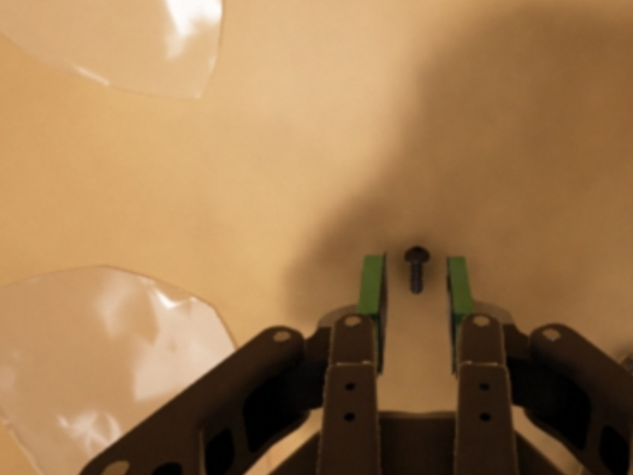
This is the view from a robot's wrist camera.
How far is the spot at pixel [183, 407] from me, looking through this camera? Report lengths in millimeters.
The camera depth at the spot at pixel [183, 407] is 130 mm.
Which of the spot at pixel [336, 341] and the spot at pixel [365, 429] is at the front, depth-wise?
Of the spot at pixel [336, 341] and the spot at pixel [365, 429], the camera is closer to the spot at pixel [365, 429].
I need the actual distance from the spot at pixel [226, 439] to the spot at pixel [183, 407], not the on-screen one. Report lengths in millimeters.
From the spot at pixel [226, 439] to the spot at pixel [183, 407] it is 16 mm.
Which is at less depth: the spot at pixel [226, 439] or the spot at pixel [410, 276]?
Of the spot at pixel [226, 439] and the spot at pixel [410, 276], the camera is closer to the spot at pixel [226, 439].
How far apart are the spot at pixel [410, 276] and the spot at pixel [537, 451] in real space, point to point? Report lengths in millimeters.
Measured in 3D, the distance from the spot at pixel [410, 276] to the spot at pixel [537, 451] is 105 mm.
